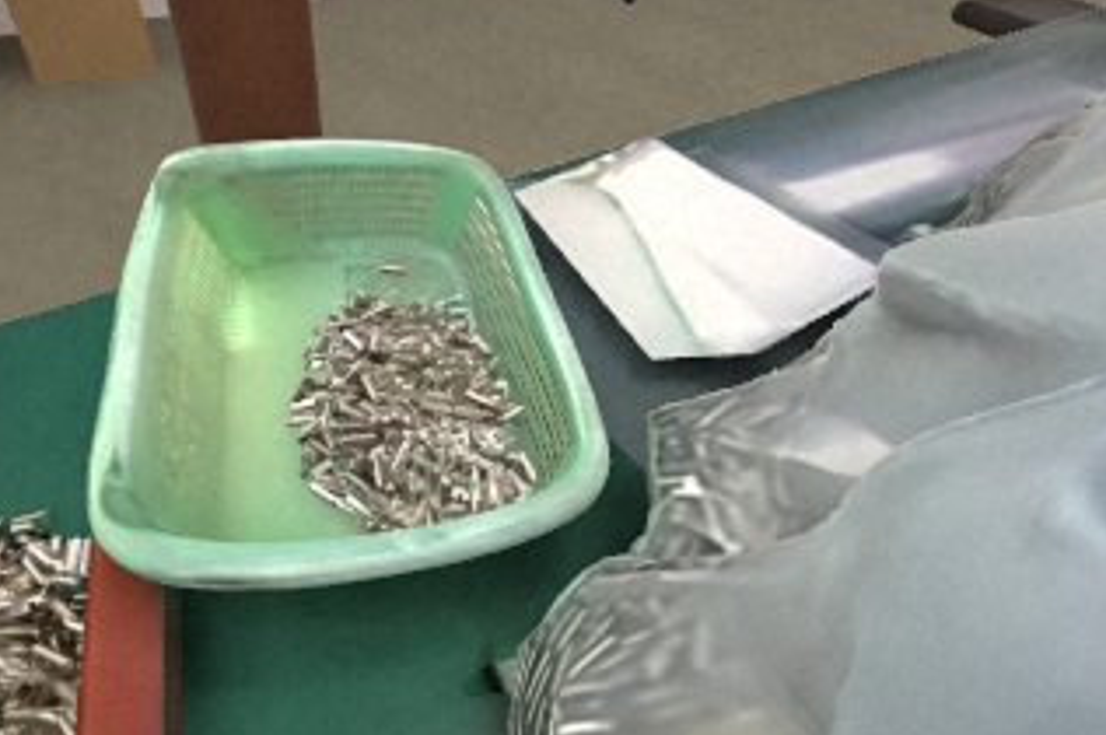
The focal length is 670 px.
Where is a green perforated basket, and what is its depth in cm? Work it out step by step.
Position in the image: (169, 453)
Opposite edges: (109, 364), (580, 364)
Span in the image = 580 − 109 = 471 px
Real span ≈ 21.9 cm
Depth = focal length × real span ÷ span in the image = 670 × 21.9 ÷ 471 = 31.2 cm
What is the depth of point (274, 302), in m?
0.452
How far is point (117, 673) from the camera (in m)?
0.250
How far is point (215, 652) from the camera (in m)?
0.288
